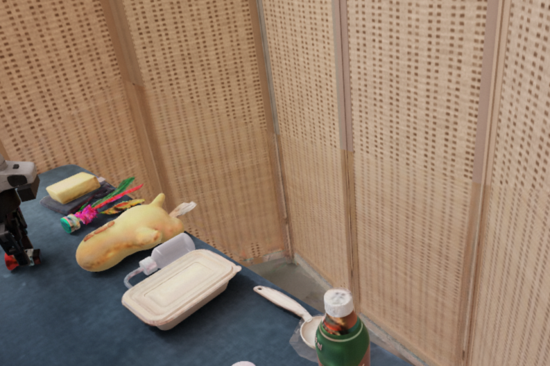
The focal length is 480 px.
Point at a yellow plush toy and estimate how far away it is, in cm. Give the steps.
Position in the image: (151, 223)
Edges: (77, 260), (193, 202)
Span in pixels = sqrt((193 - 77)**2 + (260 - 202)**2) = 130 px
Physical span ~ 27.8 cm
Distance from the camera = focal length * physical span / span in pixels = 480 * 27.8 / 130 = 102.6 cm
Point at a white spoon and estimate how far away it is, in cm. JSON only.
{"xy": [307, 328], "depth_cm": 75.4}
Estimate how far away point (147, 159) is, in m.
1.730
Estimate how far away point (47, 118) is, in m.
1.437
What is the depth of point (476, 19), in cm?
89.8
